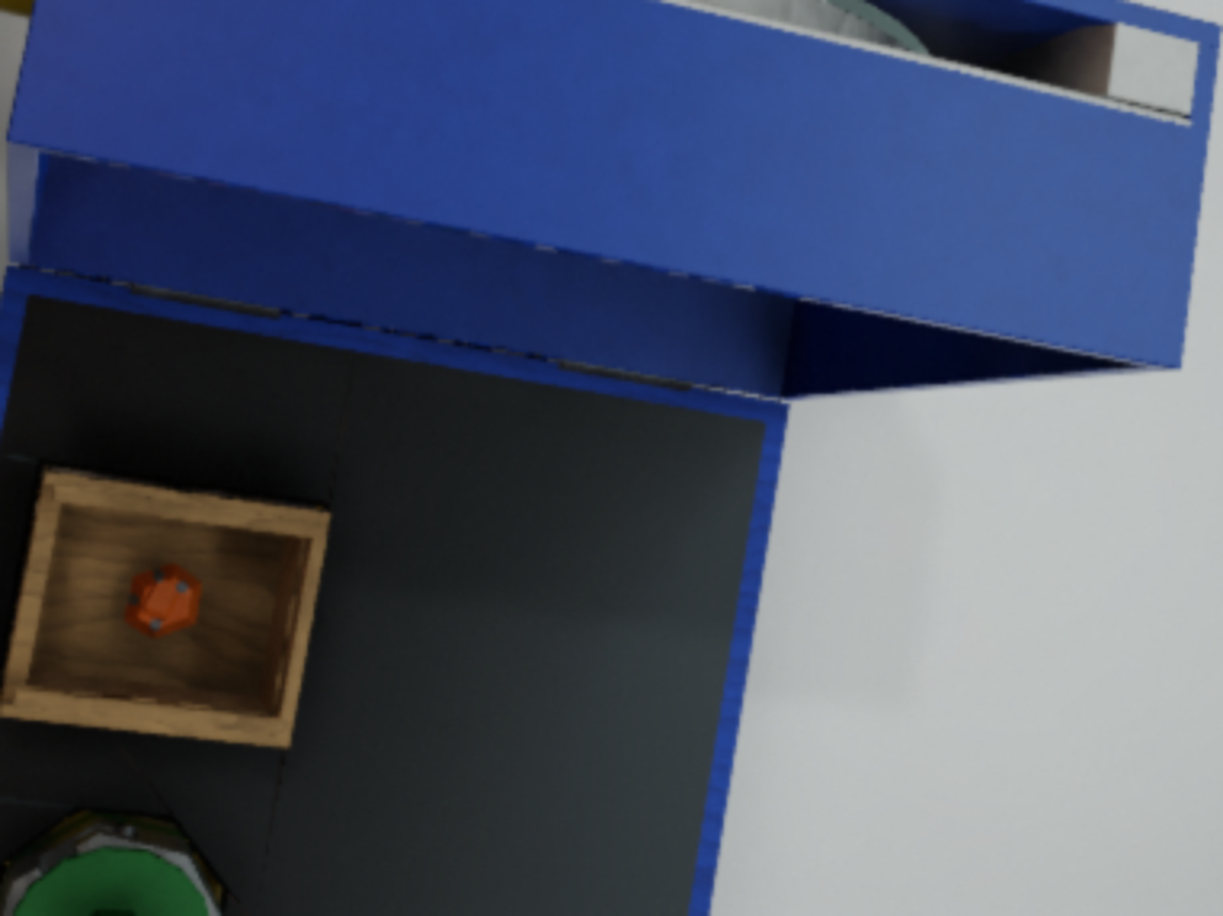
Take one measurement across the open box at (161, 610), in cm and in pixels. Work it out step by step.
Physical size ≈ 5.5 cm
Edge pixels: (19, 589), (309, 633)
Size in pixels = sqrt((309 - 19)^2 + (633 - 589)^2) = 293 px
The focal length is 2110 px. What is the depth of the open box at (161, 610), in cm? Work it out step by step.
Depth = focal length * physical size / size in pixels = 2110 * 5.5 / 293 = 39.6 cm
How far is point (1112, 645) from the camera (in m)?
0.547
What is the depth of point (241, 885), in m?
0.427
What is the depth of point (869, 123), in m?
0.301
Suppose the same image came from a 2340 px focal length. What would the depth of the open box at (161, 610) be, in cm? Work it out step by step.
Depth = focal length * physical size / size in pixels = 2340 * 5.5 / 293 = 43.9 cm
